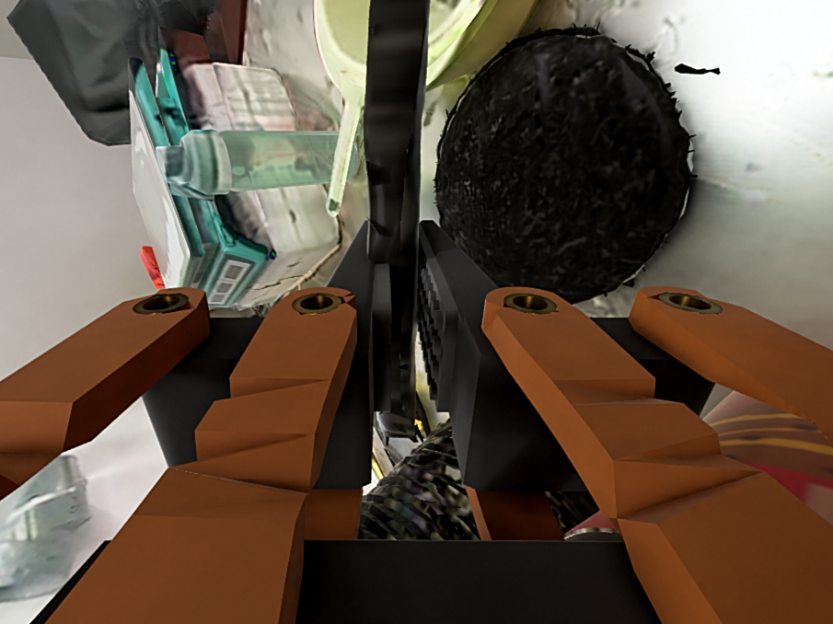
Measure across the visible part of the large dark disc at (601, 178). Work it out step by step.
Actual size ≈ 20.0 cm
Opposite edges: (450, 121), (684, 210)
Apparent size = √((684 - 450)² + (210 - 121)²) = 250 px
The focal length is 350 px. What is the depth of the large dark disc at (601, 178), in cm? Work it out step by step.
Depth = focal length · actual size / apparent size = 350 · 20.0 / 250 = 28.0 cm
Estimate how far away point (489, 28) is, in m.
0.243
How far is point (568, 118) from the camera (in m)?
0.253
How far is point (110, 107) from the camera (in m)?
0.595
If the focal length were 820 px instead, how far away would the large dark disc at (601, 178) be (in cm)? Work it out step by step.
Depth = focal length · actual size / apparent size = 820 · 20.0 / 250 = 65.6 cm
